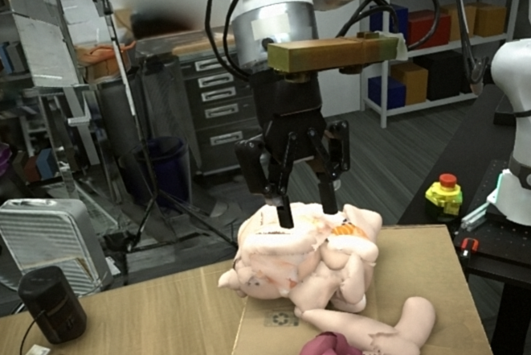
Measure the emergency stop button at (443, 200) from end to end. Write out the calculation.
Physical size ~ 11.9 cm
Edges: (443, 174), (443, 221)
Apparent size = 221 - 174 = 47 px
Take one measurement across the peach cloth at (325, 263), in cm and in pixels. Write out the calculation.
Physical size ~ 31.8 cm
Edges: (243, 223), (435, 318)
Apparent size = sqrt((435 - 243)**2 + (318 - 223)**2) = 214 px
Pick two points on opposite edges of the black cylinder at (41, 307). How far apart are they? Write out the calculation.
Physical size ~ 17.6 cm
Edges: (28, 271), (56, 344)
Apparent size = sqrt((56 - 28)**2 + (344 - 271)**2) = 78 px
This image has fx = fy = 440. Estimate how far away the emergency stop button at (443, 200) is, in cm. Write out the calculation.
Depth = focal length * physical size / apparent size = 440 * 11.9 / 47 = 111.4 cm
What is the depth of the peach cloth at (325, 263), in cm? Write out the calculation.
Depth = focal length * physical size / apparent size = 440 * 31.8 / 214 = 65.4 cm
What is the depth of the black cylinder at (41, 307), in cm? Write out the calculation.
Depth = focal length * physical size / apparent size = 440 * 17.6 / 78 = 99.3 cm
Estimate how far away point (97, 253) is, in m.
2.062
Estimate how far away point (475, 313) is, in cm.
62.4
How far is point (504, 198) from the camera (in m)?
1.045
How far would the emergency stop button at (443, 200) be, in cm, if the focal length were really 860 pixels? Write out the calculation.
Depth = focal length * physical size / apparent size = 860 * 11.9 / 47 = 217.7 cm
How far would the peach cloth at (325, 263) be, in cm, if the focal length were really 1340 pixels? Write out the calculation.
Depth = focal length * physical size / apparent size = 1340 * 31.8 / 214 = 199.1 cm
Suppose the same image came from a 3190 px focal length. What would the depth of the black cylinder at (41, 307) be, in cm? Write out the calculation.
Depth = focal length * physical size / apparent size = 3190 * 17.6 / 78 = 719.8 cm
